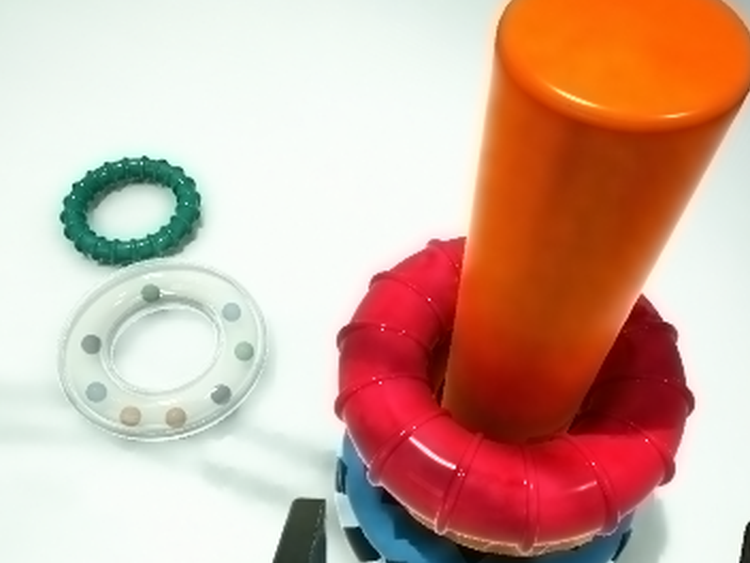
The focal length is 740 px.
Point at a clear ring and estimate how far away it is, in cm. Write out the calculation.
Location: (194, 288)
Edges: (55, 349), (267, 349)
Span in pixels = 267 − 55 = 212 px
Physical span ≈ 8.2 cm
Distance from the camera = focal length × physical span ÷ span in pixels = 740 × 8.2 ÷ 212 = 28.6 cm
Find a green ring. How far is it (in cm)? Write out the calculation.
Location: (73, 210)
Edges: (59, 217), (200, 202)
Span in pixels = √((200 − 59)² + (217 − 202)²) = 142 px
Physical span ≈ 6.3 cm
Distance from the camera = focal length × physical span ÷ span in pixels = 740 × 6.3 ÷ 142 = 32.8 cm
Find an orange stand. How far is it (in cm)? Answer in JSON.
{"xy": [563, 103], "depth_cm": 10.8}
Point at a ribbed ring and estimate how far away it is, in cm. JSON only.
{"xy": [640, 408], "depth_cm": 18.3}
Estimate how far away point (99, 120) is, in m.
0.39
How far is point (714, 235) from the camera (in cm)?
34.8
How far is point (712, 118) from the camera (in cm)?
10.8
